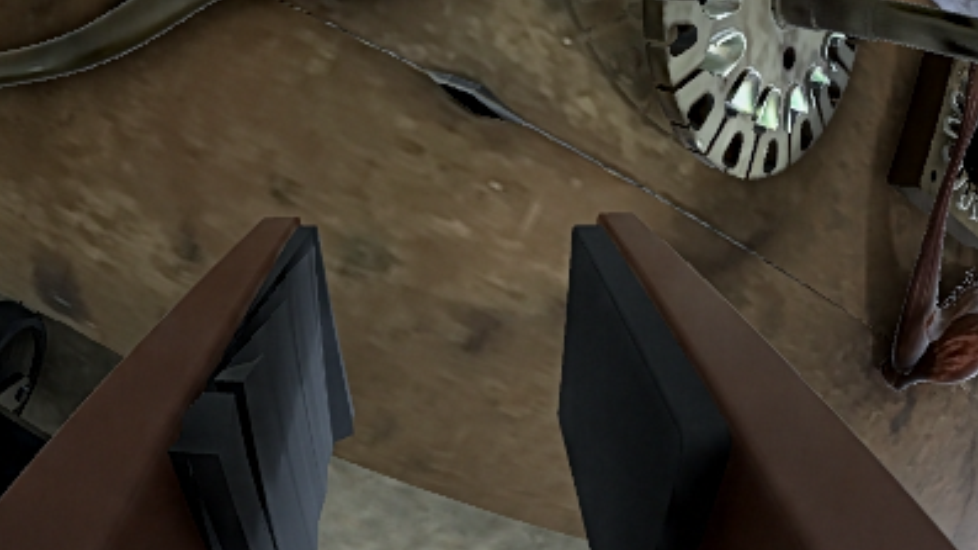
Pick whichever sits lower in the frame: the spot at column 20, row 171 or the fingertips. the fingertips
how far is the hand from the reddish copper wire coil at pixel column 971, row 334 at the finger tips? approx. 0.317 metres
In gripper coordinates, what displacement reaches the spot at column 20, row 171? 0.177 metres left, 0.014 metres down, 0.145 metres forward
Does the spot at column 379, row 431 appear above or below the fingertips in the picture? below
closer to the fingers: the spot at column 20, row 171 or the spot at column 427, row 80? the spot at column 427, row 80
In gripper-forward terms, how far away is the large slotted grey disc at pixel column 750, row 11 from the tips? approx. 0.141 metres
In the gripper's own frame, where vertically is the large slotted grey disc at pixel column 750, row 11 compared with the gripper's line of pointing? 0.040 metres up
